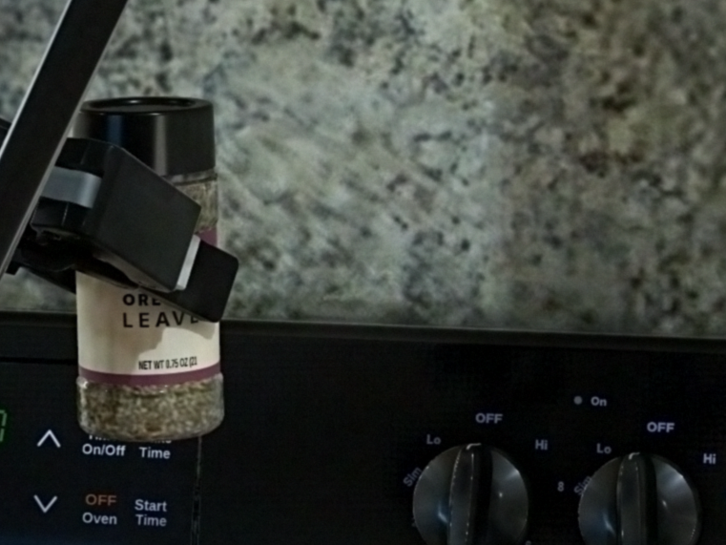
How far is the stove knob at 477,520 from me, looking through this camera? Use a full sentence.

The stove knob at 477,520 is at a depth of 4.2 feet.

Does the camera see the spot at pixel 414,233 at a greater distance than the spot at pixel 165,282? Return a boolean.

True

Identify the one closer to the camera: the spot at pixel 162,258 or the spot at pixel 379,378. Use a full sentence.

Weighing the spot at pixel 162,258 against the spot at pixel 379,378 for camera distance, the nearer is the spot at pixel 162,258.

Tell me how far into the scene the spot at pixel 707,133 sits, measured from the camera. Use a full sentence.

From the lens, the spot at pixel 707,133 is about 4.4 feet away.

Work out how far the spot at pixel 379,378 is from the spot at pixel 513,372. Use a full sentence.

The distance separating the spot at pixel 379,378 and the spot at pixel 513,372 is roughly 0.2 feet.

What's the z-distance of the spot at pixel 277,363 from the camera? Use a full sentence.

The camera's distance to the spot at pixel 277,363 comes out to 4.3 feet.

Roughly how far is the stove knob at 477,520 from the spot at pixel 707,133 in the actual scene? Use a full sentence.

The distance separating the stove knob at 477,520 and the spot at pixel 707,133 is roughly 0.7 feet.

